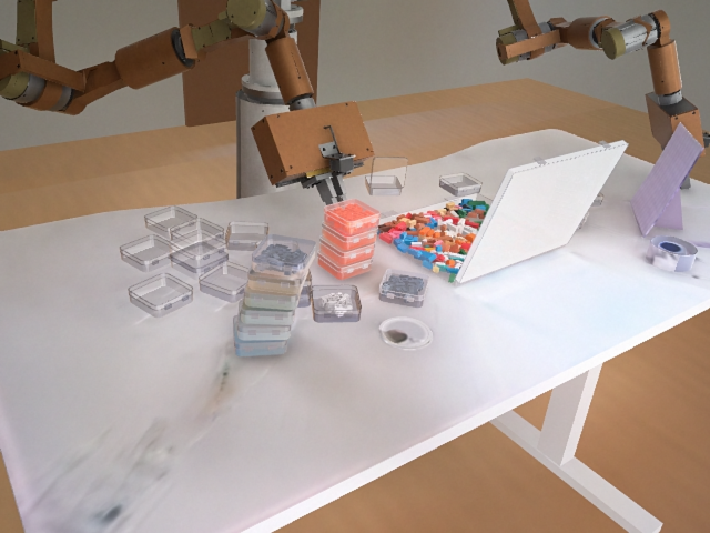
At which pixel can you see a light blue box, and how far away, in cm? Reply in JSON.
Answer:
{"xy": [256, 351], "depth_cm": 67.6}

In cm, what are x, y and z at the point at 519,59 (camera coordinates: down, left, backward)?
(-43.5, -34.6, -137.8)

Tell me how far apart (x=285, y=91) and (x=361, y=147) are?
12.8 centimetres

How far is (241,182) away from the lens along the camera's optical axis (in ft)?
4.918

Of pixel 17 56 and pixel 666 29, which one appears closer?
pixel 17 56

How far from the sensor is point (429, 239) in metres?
0.925

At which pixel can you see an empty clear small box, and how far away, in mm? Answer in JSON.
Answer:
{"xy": [468, 184], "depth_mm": 1091}

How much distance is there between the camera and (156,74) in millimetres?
914

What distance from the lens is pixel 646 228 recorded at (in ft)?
3.277

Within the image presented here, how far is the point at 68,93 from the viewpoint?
0.941 m

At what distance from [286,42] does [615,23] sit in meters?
0.619

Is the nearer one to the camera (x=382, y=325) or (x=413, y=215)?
(x=382, y=325)

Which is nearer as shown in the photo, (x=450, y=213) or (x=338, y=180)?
(x=338, y=180)

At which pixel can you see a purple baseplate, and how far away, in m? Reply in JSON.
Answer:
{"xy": [659, 181], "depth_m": 1.030}

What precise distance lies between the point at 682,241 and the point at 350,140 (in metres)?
0.497

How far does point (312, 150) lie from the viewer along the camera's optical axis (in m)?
0.872

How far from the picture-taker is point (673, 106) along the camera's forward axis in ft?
3.622

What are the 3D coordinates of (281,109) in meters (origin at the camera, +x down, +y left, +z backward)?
(-0.333, 0.157, -1.391)

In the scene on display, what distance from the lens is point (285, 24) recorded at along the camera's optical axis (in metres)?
0.891
